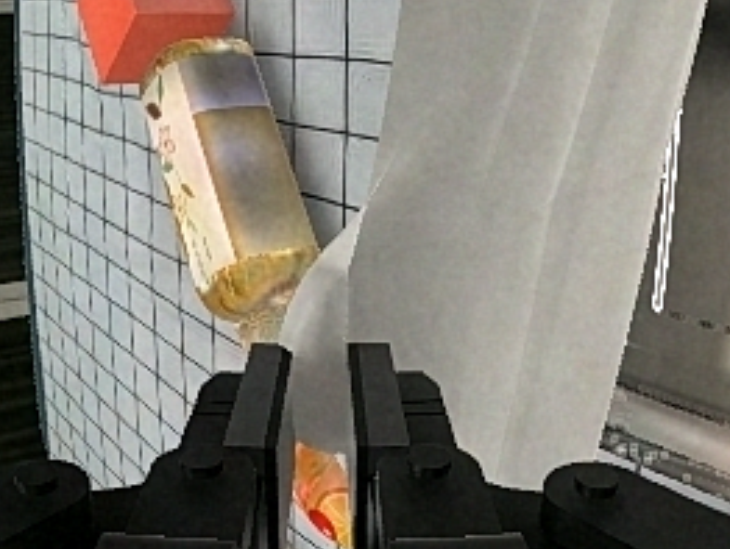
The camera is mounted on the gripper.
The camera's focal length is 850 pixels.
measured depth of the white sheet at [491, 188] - 160 millimetres
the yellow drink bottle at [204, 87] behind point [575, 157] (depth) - 255 millimetres
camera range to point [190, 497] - 89 millimetres
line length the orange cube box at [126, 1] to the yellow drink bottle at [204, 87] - 76 millimetres
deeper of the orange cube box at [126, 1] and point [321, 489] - the orange cube box at [126, 1]
